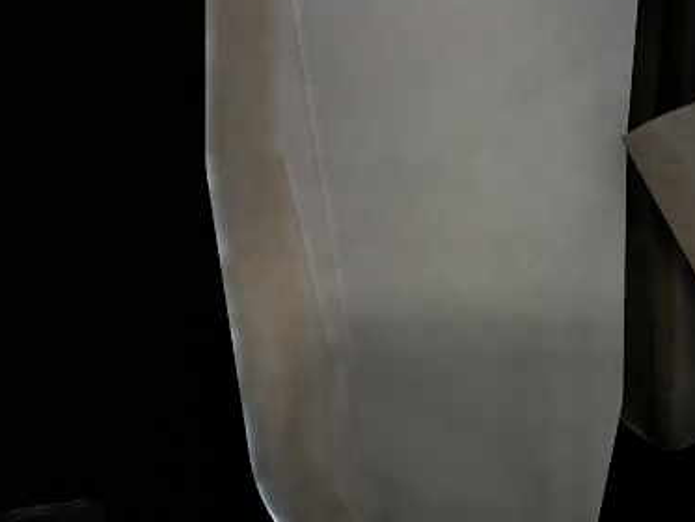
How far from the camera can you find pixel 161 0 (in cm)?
20.3

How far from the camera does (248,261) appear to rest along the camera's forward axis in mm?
122

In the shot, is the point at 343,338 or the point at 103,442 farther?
the point at 103,442

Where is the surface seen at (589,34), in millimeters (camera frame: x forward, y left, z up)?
(117, -35, 32)

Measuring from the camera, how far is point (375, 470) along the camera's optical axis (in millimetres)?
119

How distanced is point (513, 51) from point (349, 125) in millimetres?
26

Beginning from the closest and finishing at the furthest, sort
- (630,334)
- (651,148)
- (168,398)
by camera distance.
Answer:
1. (651,148)
2. (630,334)
3. (168,398)

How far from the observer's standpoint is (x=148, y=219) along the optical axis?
0.20 m

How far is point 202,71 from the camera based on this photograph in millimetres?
201

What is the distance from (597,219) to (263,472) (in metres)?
0.06

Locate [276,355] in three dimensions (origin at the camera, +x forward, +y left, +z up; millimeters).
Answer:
(121, 10, -14)

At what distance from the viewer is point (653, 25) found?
0.13 meters

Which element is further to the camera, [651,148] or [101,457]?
[101,457]

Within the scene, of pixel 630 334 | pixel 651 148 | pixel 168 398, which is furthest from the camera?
pixel 168 398

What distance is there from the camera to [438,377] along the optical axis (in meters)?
0.12

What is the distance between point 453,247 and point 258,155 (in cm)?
3.1

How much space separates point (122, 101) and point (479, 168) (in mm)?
114

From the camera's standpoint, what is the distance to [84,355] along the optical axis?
0.20 m

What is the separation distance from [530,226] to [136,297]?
112mm

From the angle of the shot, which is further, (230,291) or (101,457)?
(101,457)

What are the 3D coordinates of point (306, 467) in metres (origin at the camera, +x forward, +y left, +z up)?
(0.120, 0.006, -0.030)

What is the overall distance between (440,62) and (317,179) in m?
0.02

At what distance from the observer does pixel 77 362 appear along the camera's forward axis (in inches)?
7.85
